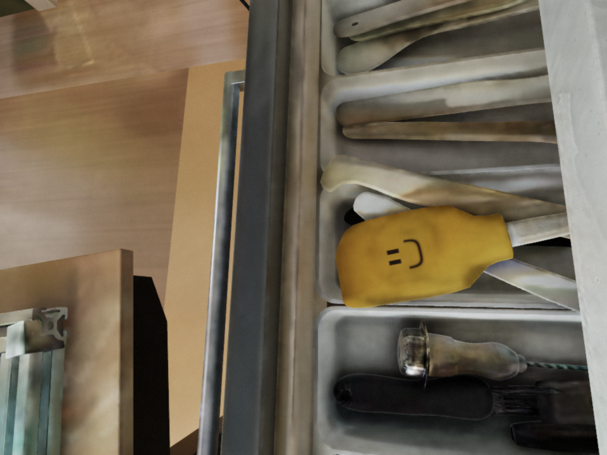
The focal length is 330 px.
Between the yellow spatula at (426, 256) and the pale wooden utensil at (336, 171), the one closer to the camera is the yellow spatula.
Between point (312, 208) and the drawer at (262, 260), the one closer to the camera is the drawer at (262, 260).
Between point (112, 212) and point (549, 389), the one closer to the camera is point (549, 389).
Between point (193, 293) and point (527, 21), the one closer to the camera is point (527, 21).
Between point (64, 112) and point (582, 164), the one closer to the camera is point (582, 164).
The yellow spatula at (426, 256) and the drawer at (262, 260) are 11.2 cm apart.
